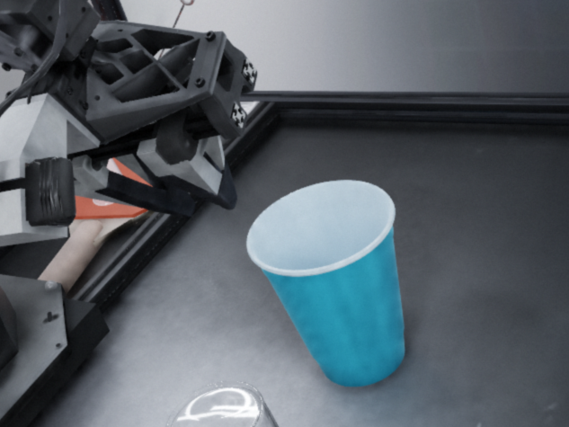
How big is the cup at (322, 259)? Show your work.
True span ≈ 13.1 cm
Opposite edges: (317, 183), (332, 381)
Span in pixels = √((332 − 317)² + (381 − 183)²) = 199 px
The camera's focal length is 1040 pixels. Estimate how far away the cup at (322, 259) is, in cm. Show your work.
Depth = focal length × true span / span in pixels = 1040 × 13.1 / 199 = 68.5 cm
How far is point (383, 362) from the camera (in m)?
0.671
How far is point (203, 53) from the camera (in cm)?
51.7
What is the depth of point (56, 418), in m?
0.755
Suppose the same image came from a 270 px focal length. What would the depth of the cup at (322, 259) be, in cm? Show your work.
Depth = focal length × true span / span in pixels = 270 × 13.1 / 199 = 17.8 cm
